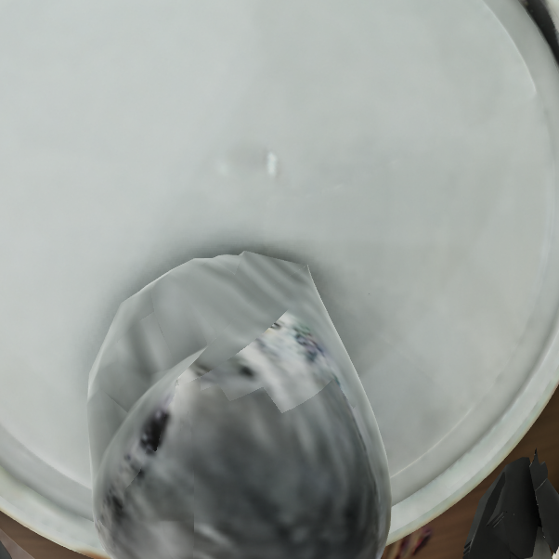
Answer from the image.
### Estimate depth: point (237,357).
approximately 92 mm

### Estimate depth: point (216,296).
approximately 114 mm

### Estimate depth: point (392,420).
approximately 183 mm

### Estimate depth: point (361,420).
approximately 109 mm

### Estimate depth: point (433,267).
approximately 174 mm

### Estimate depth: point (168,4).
approximately 138 mm

